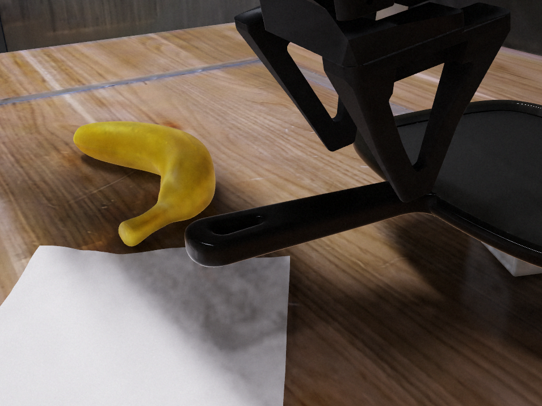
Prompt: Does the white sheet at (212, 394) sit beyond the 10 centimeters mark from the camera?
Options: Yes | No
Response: Yes

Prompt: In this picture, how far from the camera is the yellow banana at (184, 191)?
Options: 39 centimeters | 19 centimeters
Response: 39 centimeters

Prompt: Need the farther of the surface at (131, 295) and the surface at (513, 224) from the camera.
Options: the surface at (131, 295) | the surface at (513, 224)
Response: the surface at (131, 295)

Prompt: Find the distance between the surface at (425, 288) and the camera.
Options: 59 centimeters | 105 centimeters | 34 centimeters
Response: 34 centimeters

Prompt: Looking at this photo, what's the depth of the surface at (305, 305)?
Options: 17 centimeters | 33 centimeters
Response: 33 centimeters

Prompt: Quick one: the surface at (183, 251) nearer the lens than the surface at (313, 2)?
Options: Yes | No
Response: No

